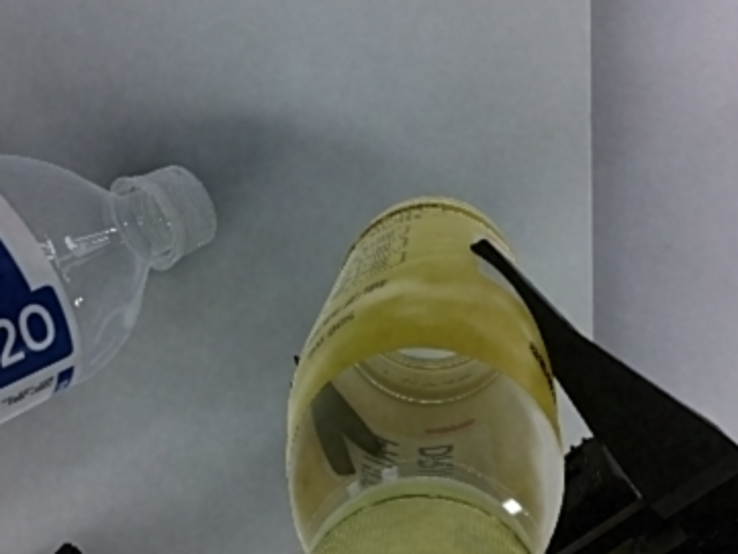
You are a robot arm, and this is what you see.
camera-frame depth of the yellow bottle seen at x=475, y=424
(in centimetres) roughly 9.9 cm
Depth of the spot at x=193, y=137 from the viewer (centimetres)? roughly 28.3 cm
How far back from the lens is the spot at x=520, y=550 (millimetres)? roughly 80 mm
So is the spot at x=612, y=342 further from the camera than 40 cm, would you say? yes
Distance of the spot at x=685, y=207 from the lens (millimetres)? roughly 547 mm
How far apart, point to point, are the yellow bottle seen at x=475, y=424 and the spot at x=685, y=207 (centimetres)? roughly 52.0 cm
